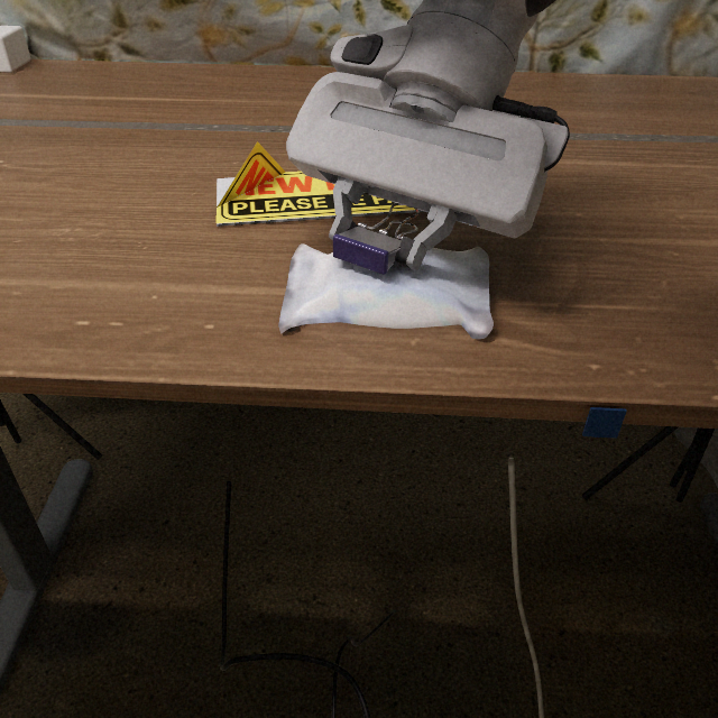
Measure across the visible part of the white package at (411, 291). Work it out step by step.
Actual size ≈ 15.7 cm
Opposite edges: (286, 291), (489, 292)
Apparent size = √((489 − 286)² + (292 − 291)²) = 203 px
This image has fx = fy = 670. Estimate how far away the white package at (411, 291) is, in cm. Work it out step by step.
Depth = focal length × actual size ÷ apparent size = 670 × 15.7 ÷ 203 = 51.8 cm
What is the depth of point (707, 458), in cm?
160.4
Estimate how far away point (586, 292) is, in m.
0.529
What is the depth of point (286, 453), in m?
1.636
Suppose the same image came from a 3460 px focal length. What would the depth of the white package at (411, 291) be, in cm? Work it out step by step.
Depth = focal length × actual size ÷ apparent size = 3460 × 15.7 ÷ 203 = 267.6 cm
